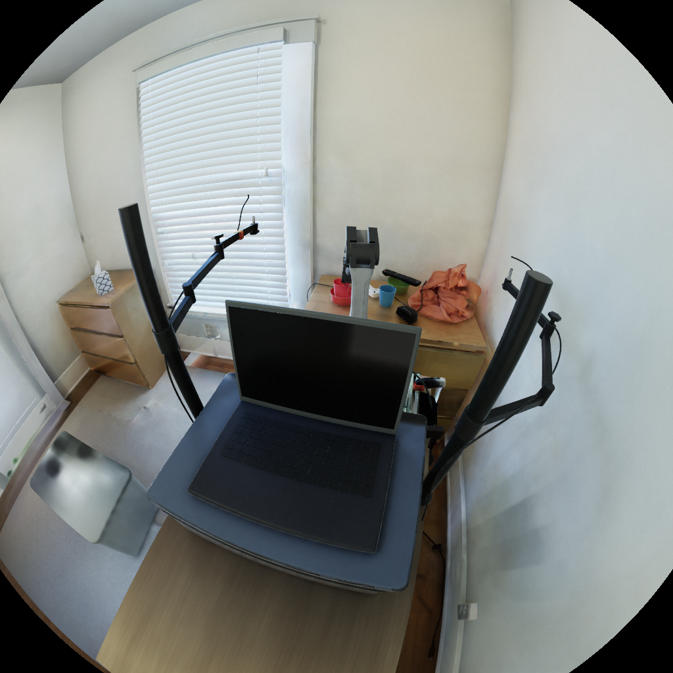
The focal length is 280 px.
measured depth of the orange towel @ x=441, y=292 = 1.248 m
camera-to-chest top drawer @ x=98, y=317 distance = 1.372 m
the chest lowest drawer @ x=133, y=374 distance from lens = 1.662 m
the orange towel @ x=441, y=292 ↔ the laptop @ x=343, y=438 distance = 0.951 m
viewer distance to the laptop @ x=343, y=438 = 0.531 m
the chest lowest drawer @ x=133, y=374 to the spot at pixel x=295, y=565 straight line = 1.931 m
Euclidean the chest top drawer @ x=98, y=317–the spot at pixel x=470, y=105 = 2.395 m
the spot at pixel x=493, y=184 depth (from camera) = 1.083 m
